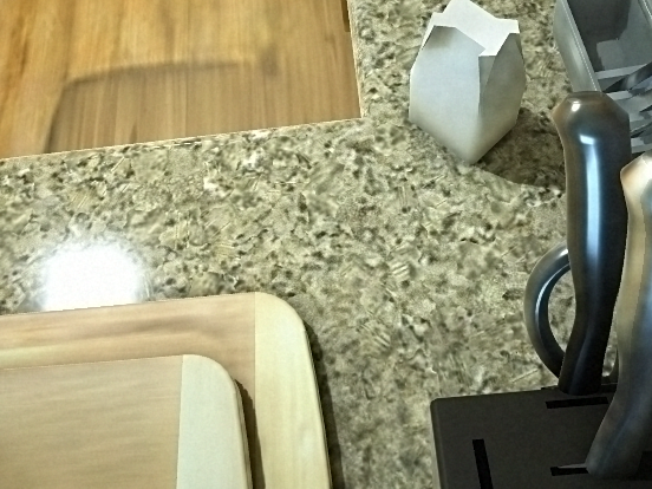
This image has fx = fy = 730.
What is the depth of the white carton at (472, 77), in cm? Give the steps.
Physical size ~ 7.5 cm
Edges: (417, 56), (522, 96)
Size in pixels = sqrt((522 - 417)**2 + (96 - 56)**2) = 112 px
Depth = focal length * physical size / size in pixels = 730 * 7.5 / 112 = 48.9 cm
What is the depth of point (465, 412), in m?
0.259
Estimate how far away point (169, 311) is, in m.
0.442
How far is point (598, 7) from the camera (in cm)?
47.2
